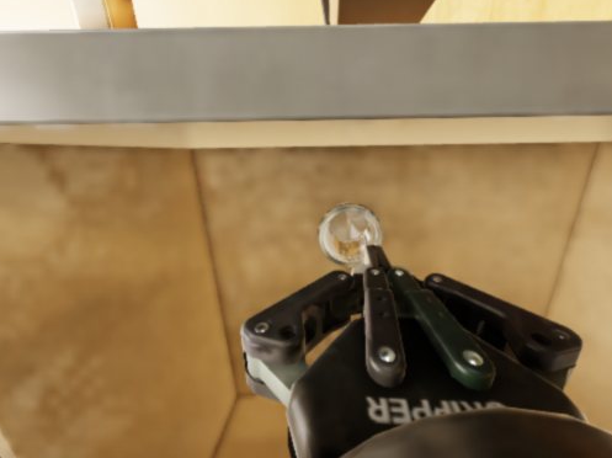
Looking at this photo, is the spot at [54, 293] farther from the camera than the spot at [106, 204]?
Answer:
No
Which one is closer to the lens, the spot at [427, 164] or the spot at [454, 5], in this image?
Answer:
The spot at [427, 164]
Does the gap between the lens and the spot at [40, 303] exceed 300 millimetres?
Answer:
No
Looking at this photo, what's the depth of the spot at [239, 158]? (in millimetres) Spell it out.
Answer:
Three hundred fifty millimetres
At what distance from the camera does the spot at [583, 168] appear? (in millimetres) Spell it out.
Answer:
Two hundred eighty-three millimetres
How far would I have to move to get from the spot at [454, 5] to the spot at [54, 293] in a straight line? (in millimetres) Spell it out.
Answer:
Nine hundred forty millimetres
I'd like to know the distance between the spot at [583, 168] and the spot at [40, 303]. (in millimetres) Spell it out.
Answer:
Six hundred twenty-five millimetres
